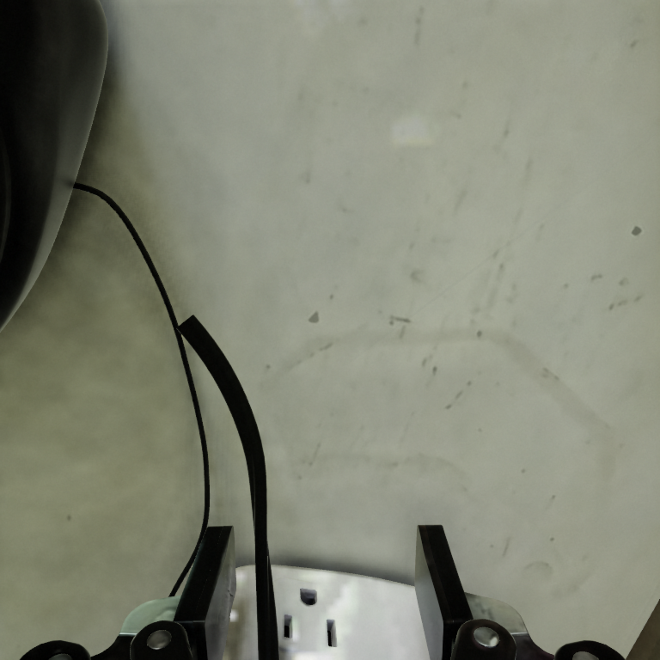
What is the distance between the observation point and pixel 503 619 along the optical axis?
13.2 centimetres

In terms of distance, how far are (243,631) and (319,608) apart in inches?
0.94

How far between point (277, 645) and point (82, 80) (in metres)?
0.14

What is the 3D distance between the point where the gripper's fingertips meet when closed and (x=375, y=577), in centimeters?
3.8

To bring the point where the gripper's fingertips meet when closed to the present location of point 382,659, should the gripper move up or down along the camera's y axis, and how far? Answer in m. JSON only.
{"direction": "down", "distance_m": 0.031}

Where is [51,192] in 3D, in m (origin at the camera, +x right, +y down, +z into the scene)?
(-0.056, -0.028, 0.118)

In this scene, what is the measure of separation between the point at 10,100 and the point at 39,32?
1.3 cm

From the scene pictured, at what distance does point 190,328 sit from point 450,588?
0.09 meters

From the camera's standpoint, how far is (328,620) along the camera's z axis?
6.93 inches

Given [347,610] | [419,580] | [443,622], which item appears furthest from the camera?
[347,610]

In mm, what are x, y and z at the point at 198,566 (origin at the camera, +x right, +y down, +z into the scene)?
(-32, 59, 146)

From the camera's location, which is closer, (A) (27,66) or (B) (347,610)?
(A) (27,66)

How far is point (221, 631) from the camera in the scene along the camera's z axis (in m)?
0.14

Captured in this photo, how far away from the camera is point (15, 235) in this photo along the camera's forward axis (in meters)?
0.12

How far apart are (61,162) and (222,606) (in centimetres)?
10.7

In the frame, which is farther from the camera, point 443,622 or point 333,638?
point 333,638

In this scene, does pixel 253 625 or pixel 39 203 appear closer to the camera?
pixel 39 203

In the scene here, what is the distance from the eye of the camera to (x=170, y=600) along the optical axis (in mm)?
139

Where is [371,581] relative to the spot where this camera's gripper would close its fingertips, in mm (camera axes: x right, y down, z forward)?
(15, 20, 25)

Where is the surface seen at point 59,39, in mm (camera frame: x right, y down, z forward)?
(-50, -53, 108)

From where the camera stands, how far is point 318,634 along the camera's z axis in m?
0.17

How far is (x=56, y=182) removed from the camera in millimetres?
119

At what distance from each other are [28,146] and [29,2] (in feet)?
0.08

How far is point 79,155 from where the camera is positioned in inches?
5.20

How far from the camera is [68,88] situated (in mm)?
114

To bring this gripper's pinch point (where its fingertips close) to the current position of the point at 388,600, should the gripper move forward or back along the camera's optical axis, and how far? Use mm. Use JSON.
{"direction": "forward", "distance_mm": 19}

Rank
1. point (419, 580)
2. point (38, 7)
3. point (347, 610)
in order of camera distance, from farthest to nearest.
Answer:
point (347, 610), point (419, 580), point (38, 7)
